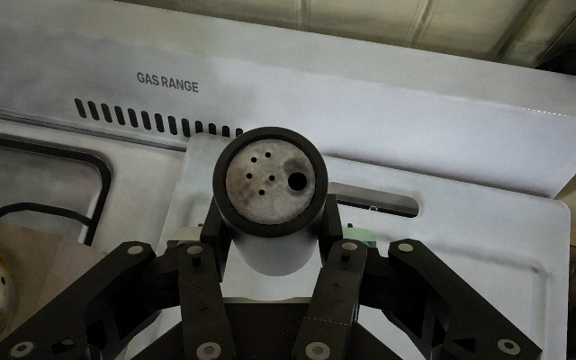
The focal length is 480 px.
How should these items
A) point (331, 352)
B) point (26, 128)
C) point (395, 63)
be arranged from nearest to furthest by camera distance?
point (331, 352)
point (395, 63)
point (26, 128)

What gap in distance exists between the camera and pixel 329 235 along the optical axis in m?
0.17

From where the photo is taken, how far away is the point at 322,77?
0.32 meters

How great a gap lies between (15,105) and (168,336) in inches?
13.76

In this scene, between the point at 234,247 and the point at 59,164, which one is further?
the point at 59,164

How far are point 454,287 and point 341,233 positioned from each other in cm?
4.6

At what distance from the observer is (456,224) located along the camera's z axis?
349 mm

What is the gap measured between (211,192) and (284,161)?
0.21 metres

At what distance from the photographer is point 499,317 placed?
0.430 ft

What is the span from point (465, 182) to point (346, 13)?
0.16 meters

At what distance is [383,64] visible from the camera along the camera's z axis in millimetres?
320

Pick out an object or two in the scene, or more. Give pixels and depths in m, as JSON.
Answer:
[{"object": "black cylinder shaker", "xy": [267, 217], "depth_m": 0.153}, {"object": "stove grate", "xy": [70, 214], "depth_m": 0.372}]

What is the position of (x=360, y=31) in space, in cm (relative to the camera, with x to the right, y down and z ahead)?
(5.4, -11.1, 35.9)

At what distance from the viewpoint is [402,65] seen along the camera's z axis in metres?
0.32

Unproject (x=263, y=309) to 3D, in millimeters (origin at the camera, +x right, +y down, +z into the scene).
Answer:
(-7, 37, 137)

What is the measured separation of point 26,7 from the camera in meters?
0.34

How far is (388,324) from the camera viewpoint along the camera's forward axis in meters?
0.33

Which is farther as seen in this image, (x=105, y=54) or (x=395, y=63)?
(x=105, y=54)
